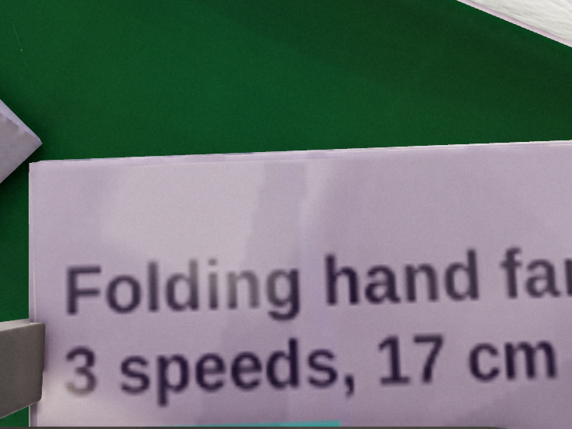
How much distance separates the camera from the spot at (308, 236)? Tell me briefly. Maybe 8.6cm.
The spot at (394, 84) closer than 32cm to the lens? Yes
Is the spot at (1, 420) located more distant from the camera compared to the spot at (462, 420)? Yes
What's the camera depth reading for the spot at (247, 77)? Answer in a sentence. The camera is 19.1cm from the spot at (247, 77).
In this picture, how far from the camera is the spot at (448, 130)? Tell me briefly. 18.6cm, roughly.
